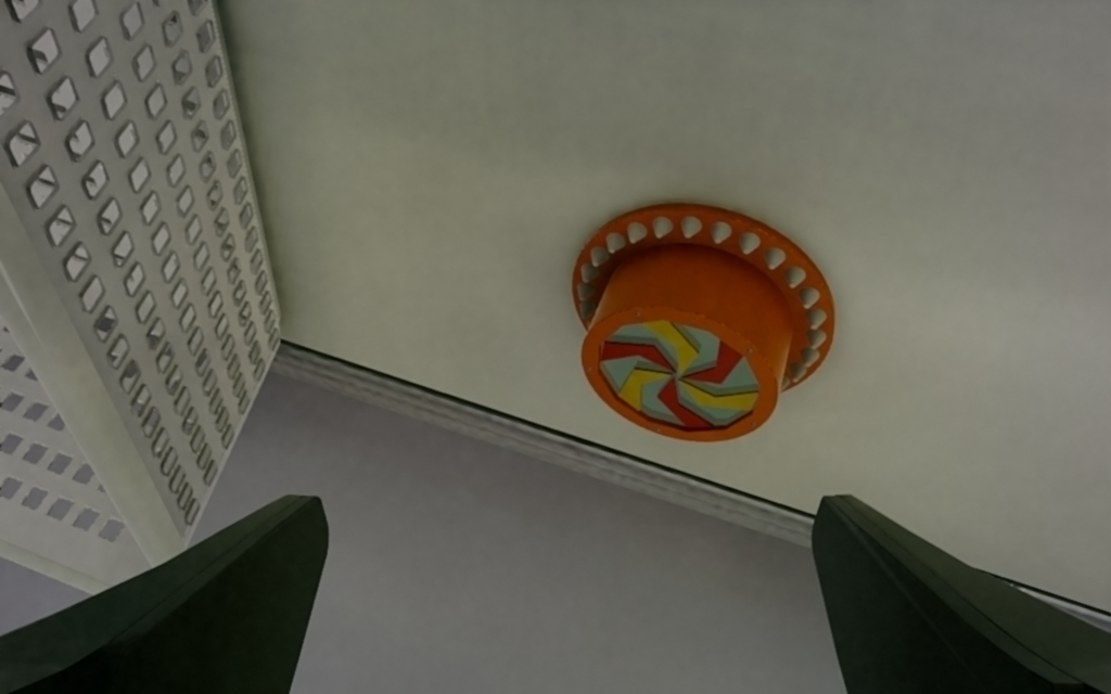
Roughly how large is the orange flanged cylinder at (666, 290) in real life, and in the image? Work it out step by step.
Actual size ≈ 7.0 cm
Opposite edges: (601, 226), (777, 399)
Apparent size = √((777 − 601)² + (399 − 226)²) = 247 px
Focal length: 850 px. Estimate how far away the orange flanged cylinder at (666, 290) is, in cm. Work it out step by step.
Distance from the camera = focal length × actual size ÷ apparent size = 850 × 7.0 ÷ 247 = 24.1 cm
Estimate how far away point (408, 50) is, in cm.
22.6
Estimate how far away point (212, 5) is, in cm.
23.3
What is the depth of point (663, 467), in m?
0.36
